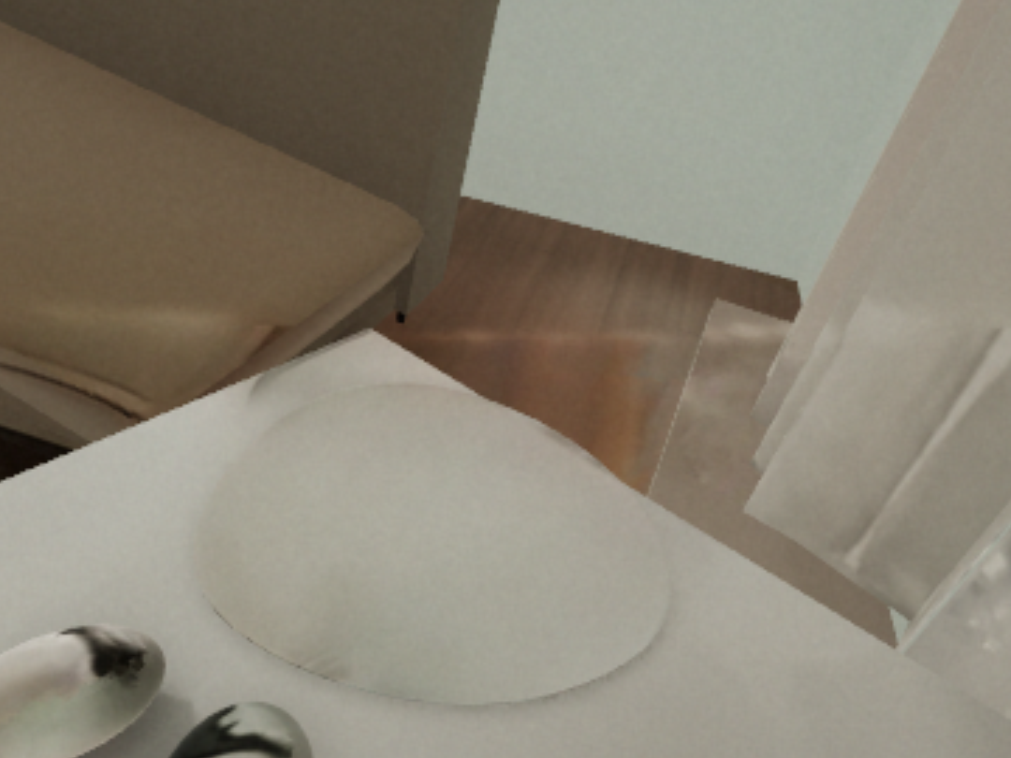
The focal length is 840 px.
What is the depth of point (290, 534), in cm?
39.8
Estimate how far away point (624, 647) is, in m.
0.39
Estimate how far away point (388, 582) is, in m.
0.39
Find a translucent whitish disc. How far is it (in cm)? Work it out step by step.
Pixel: (459, 574)
Edge pixels: (222, 477), (662, 624)
Span in pixels = sqrt((662 - 222)^2 + (624 - 477)^2) = 464 px
Physical span ≈ 22.8 cm
Distance from the camera = focal length * physical span / span in pixels = 840 * 22.8 / 464 = 41.3 cm
